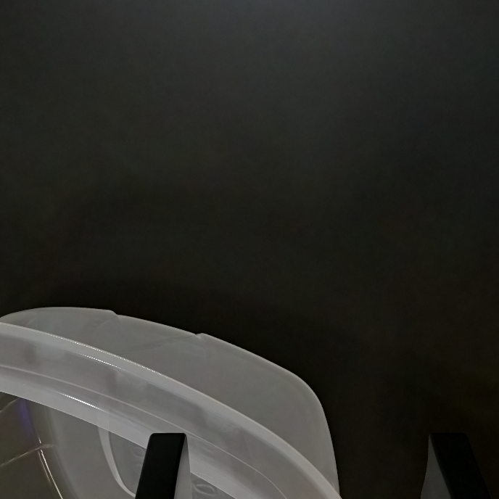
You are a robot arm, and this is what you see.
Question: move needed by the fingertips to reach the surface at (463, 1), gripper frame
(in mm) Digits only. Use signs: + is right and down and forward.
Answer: (33, -89, 39)

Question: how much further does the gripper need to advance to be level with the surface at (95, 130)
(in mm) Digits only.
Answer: 75

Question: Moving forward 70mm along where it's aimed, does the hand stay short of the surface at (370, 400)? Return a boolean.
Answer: false

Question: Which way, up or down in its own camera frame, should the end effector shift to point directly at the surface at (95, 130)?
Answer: up

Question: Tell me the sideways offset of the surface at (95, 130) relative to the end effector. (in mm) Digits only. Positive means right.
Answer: -60

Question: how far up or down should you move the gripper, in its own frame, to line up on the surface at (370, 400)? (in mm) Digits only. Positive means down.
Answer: 25

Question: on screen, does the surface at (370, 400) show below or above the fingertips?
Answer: above

